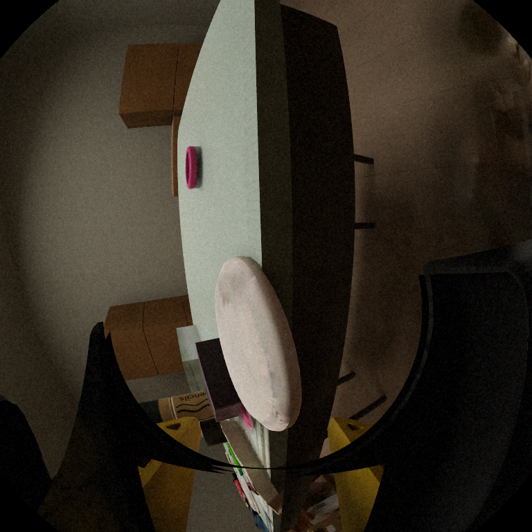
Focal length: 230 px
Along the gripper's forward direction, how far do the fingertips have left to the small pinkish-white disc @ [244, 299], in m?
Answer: Roughly 0.034 m.
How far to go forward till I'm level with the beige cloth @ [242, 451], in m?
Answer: Roughly 0.092 m.
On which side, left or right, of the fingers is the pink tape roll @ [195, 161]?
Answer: Left.
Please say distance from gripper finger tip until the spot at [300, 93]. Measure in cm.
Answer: Roughly 19.8 cm.
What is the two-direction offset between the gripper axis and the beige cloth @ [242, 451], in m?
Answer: Left by 0.028 m, then down by 0.179 m.
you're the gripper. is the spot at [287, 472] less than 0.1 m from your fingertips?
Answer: Nope.
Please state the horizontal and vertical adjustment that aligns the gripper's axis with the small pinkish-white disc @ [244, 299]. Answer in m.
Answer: Left by 0.009 m, then up by 0.051 m.
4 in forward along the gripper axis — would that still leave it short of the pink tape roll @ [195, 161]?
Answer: Yep.
